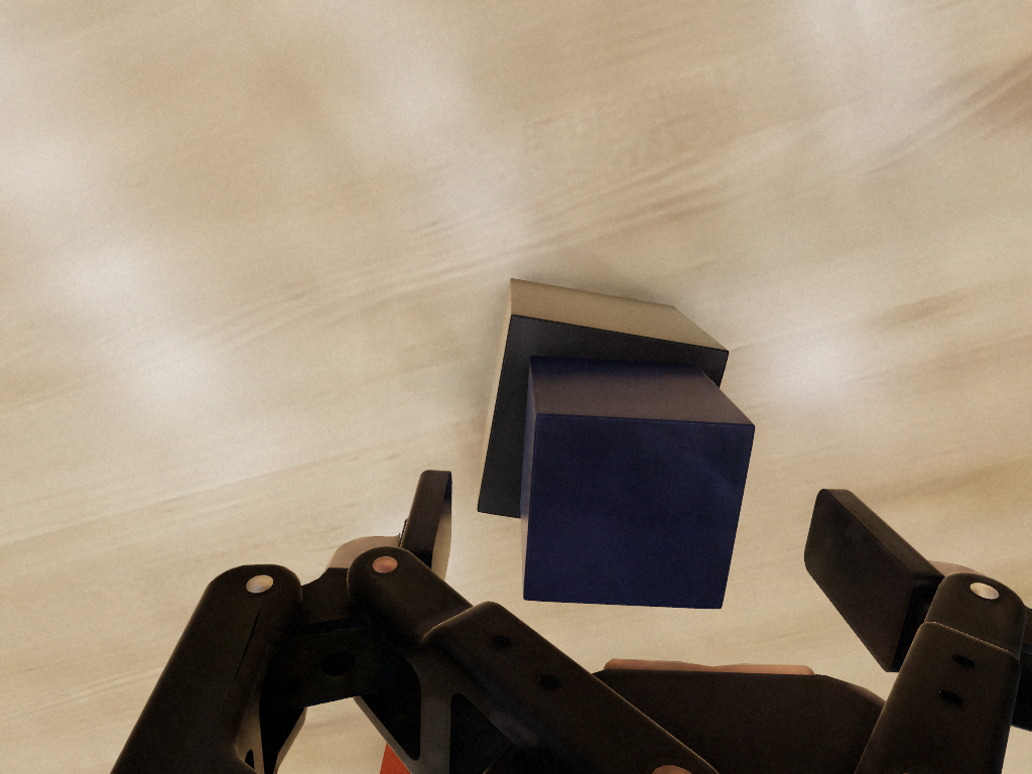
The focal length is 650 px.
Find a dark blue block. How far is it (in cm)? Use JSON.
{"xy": [633, 465], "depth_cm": 14.8}
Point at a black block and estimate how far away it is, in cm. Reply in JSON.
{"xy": [527, 314], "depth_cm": 19.1}
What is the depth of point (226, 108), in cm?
23.3
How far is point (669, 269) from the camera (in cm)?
25.2
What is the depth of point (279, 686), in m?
0.101
